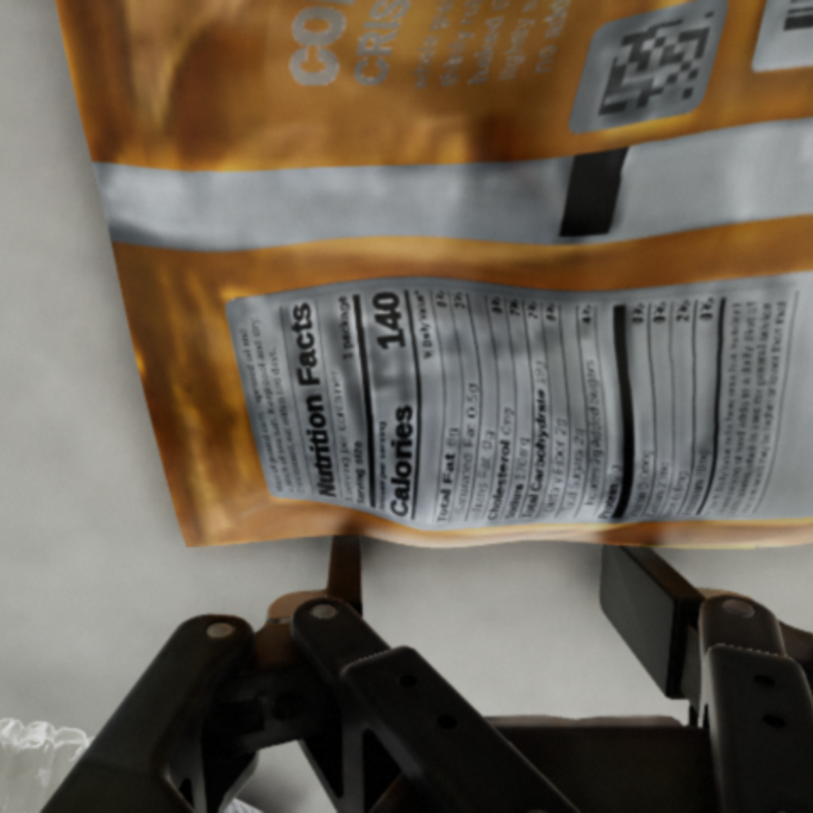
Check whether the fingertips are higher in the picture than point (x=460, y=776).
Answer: Yes.
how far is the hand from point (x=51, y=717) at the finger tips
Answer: 0.135 meters away.
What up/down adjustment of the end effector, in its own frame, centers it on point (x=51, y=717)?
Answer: You'd move 0.056 meters down.
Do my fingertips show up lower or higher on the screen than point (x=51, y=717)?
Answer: In the picture, the fingertips appear higher than point (x=51, y=717).
